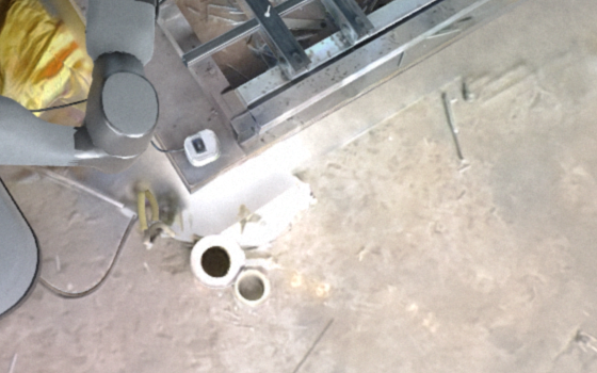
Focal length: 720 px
Is the point at [0, 238] further away from the camera than the metal bar at [230, 110]? -> yes
Check which of the point at [181, 101] and the point at [118, 27] is farther from the camera. -> point at [181, 101]
What's the as-the-crow-flies distance from the white rounded box at [206, 149] to the metal bar at [230, 110], in m? Leave out the unit. -> 0.09
Please report the distance between the lens and the white rounded box at [206, 149]. Measure in m. Leave out the unit. -> 1.26
Tell which is farther away: the point at [197, 88] or the point at [4, 132]. -> point at [197, 88]
distance camera the point at [253, 102]
Measure in m. Leave out the unit. -> 1.29
What is the true 3D distance from the point at [197, 88] to the point at [181, 101], in m? Leave out the unit. -> 0.04
